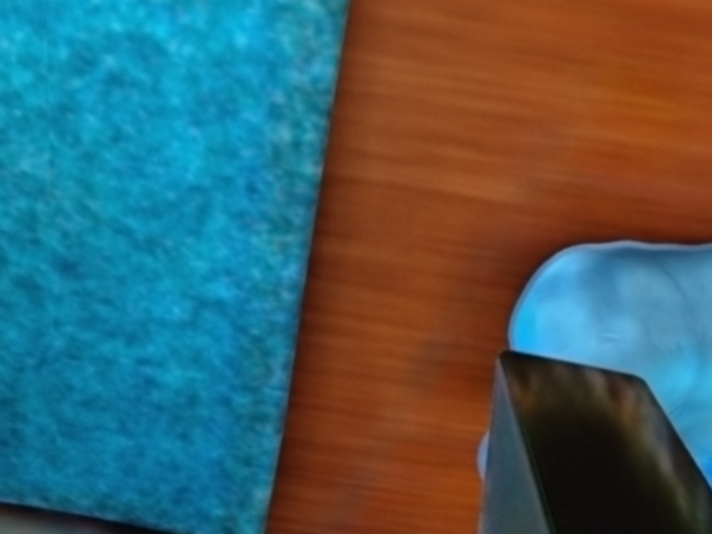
Query: What is the distance between the camera and the surface at (641, 457)? I need it in millimeters.
Result: Approximately 107 millimetres.
Query: How far apart, point to point, are the surface at (615, 508) and the surface at (18, 209)? I need it in millimeters.
Result: roughly 107 millimetres
Query: How far off is the surface at (90, 434) from whoever took this picture? I need it in millimeters.
Result: The surface at (90, 434) sits about 214 millimetres away.
Query: Is the surface at (615, 508) further back in the scene than the surface at (246, 224)? Write 1 for yes and 0 for no.
Result: 0
Query: I want the one farther from the camera, the surface at (105, 30) or the surface at (390, 363).
Result: Farther: the surface at (390, 363)
Query: Estimate the camera's range to the surface at (18, 209). I need it in millimeters.
Result: Close to 186 millimetres.
Query: What's the length of the vector from the surface at (246, 224) to the surface at (390, 363)? I need it in millimeters.
Result: 36 millimetres or so.
